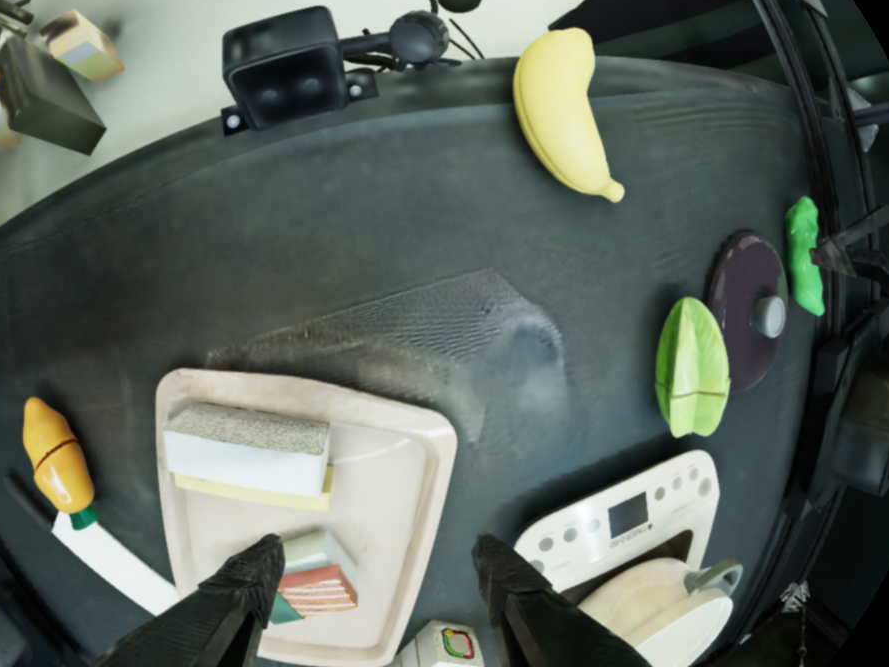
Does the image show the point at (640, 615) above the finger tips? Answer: No.
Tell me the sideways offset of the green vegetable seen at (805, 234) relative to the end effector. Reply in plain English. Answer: Something like 31.0 centimeters to the right.
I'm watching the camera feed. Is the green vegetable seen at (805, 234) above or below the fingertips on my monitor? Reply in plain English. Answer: The green vegetable seen at (805, 234) appears above the fingertips in the 2D image.
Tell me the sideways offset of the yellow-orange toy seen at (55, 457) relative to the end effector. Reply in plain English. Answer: Something like 18.2 centimeters to the left.
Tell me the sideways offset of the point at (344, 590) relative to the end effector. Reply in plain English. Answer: Something like 1.9 centimeters to the left.
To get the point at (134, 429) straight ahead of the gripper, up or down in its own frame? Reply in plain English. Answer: Go down.
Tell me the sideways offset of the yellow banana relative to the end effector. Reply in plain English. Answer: Something like 7.6 centimeters to the right.
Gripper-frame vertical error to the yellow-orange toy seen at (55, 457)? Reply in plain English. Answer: Shift 2.4 centimeters down.
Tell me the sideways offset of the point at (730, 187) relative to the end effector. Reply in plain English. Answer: Something like 23.0 centimeters to the right.
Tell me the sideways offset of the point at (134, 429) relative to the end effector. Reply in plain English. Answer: Something like 13.9 centimeters to the left.
